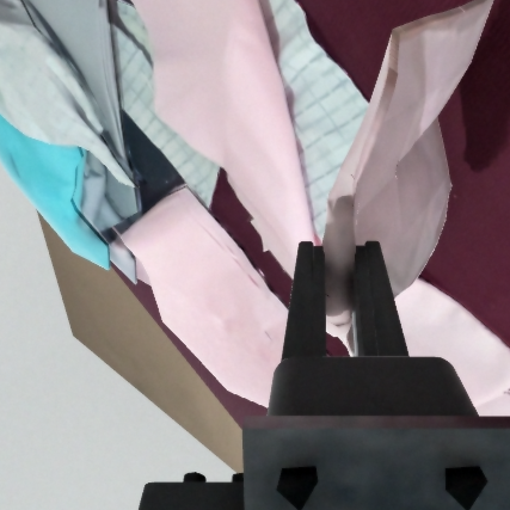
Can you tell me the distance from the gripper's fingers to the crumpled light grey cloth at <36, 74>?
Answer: 0.390m
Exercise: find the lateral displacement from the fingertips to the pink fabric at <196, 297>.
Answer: left: 0.122m
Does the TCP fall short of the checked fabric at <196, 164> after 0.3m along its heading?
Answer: nope
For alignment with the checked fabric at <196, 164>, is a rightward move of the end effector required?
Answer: nope
